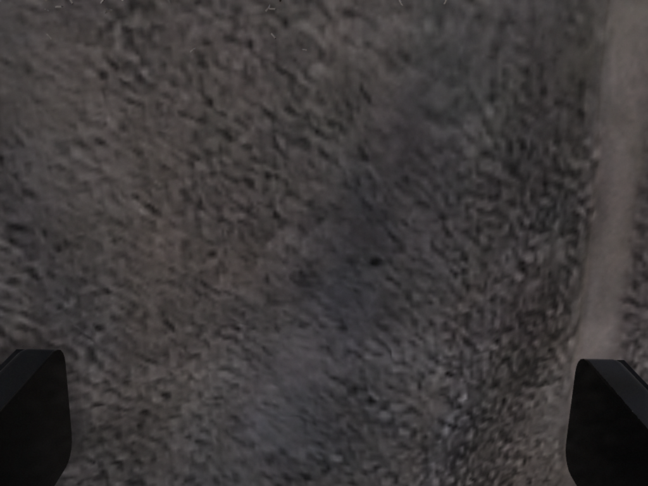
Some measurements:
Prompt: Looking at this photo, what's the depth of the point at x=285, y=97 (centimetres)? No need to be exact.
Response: 13

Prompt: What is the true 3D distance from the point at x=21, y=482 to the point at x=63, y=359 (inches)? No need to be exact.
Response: 1

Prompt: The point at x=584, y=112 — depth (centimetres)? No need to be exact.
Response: 13

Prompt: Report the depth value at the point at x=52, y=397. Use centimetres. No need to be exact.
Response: 12

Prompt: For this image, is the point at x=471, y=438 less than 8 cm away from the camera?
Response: no

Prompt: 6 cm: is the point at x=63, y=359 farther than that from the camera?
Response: yes

